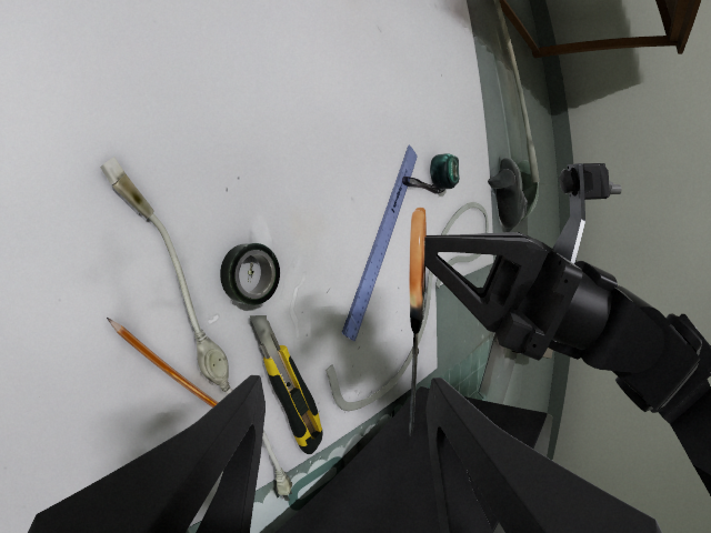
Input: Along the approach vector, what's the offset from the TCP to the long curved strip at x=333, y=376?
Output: 25.6 cm
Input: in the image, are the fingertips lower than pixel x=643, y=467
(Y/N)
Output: N
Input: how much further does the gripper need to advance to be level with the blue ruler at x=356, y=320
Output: 31.8 cm
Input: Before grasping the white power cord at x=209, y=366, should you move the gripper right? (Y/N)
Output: N
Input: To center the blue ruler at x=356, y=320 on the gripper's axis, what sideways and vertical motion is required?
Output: 0.8 cm to the right / 19.1 cm down
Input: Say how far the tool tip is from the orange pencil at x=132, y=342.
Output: 23.1 cm
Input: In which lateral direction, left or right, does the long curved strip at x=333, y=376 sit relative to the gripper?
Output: left
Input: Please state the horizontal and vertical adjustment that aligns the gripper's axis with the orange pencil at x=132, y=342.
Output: 17.4 cm to the left / 8.6 cm down
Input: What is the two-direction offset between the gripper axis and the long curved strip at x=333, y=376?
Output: 2.0 cm to the left / 23.4 cm down
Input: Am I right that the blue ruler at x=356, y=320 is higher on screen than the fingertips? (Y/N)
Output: Y
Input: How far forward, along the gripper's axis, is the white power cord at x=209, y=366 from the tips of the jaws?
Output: 15.2 cm
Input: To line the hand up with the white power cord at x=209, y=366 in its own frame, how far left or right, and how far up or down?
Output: 12.3 cm to the left / 12.9 cm down
